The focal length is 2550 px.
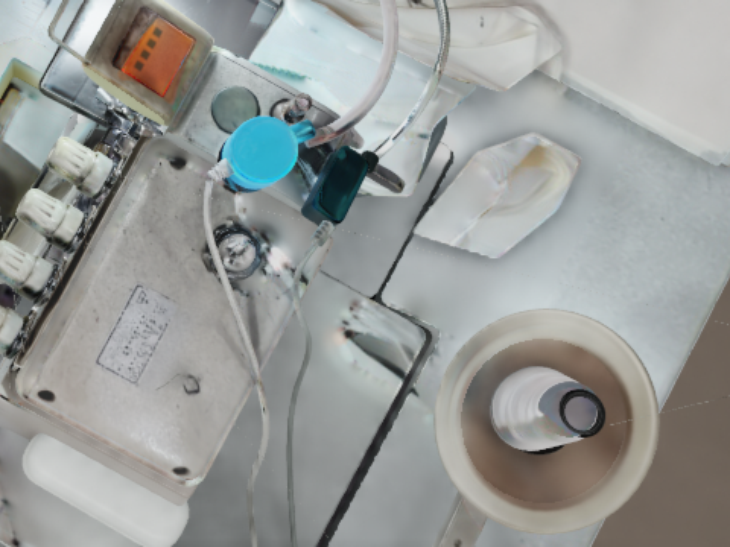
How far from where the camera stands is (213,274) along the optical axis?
1404 millimetres

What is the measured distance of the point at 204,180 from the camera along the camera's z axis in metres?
1.41

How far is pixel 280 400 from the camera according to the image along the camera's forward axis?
1615mm

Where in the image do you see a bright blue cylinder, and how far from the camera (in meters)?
(268, 137), 1.358 meters

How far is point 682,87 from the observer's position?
5.513 feet

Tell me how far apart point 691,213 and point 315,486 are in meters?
0.31

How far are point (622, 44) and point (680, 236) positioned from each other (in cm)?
13.1

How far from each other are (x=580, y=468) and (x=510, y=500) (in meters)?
0.05

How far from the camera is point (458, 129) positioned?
1.66 meters

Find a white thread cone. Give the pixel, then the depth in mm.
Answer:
[526, 400], 1399 mm

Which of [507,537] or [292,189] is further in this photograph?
[507,537]

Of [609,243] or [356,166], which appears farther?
[609,243]

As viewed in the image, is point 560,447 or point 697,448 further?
point 697,448

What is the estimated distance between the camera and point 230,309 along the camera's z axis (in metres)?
1.40

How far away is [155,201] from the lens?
1.40 m

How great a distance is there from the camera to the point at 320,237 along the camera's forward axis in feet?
4.52

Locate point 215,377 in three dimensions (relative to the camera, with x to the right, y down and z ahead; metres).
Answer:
(-0.082, 0.057, 1.399)

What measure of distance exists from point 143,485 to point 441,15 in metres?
0.31

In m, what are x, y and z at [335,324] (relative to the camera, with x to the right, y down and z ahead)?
(-0.019, 0.032, 1.627)

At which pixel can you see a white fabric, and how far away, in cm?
[491,192], 164.8 cm
